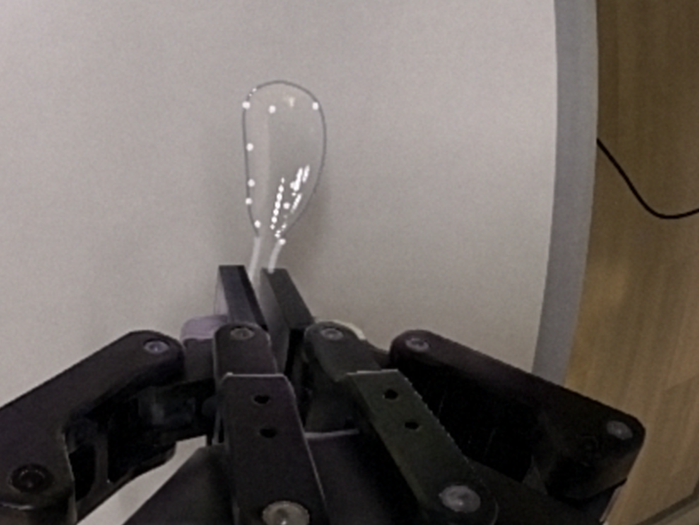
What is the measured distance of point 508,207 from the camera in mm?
260

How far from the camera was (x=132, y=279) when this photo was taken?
0.214m

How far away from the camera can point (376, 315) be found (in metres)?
0.256

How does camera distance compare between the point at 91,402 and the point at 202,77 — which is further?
the point at 202,77

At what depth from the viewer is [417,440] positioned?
0.097 m

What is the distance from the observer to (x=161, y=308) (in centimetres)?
22.2

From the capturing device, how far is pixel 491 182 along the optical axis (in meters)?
0.252

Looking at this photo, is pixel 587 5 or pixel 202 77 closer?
pixel 202 77

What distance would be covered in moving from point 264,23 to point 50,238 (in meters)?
0.107

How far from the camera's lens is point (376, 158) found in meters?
0.230

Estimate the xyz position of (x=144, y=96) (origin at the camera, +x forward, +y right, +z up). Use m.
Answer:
(0.192, -0.067, 0.055)

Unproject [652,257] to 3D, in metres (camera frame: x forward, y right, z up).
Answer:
(1.362, 0.721, -0.009)

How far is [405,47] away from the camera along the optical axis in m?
0.219

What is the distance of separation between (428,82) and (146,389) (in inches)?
6.33

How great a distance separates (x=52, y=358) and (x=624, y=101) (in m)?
1.235

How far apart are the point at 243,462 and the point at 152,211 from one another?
0.467ft

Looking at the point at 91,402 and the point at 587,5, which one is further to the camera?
the point at 587,5
